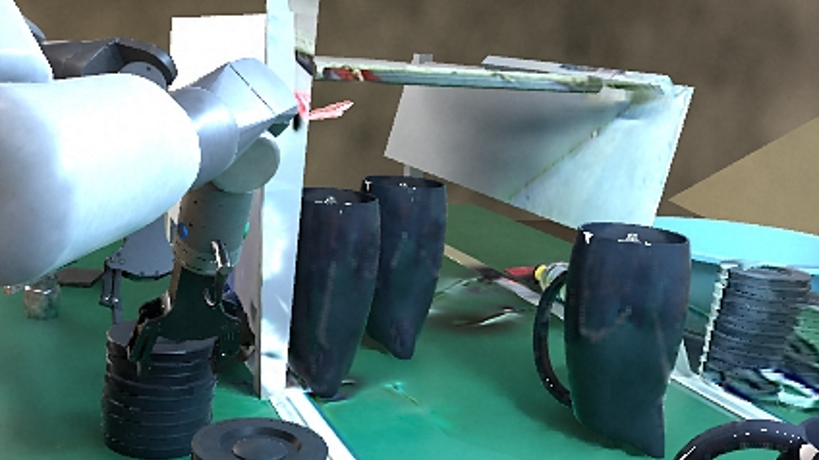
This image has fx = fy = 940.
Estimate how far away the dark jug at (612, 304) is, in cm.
103.9
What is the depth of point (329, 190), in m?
1.182
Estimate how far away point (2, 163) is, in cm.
37.7
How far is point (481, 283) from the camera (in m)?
1.698
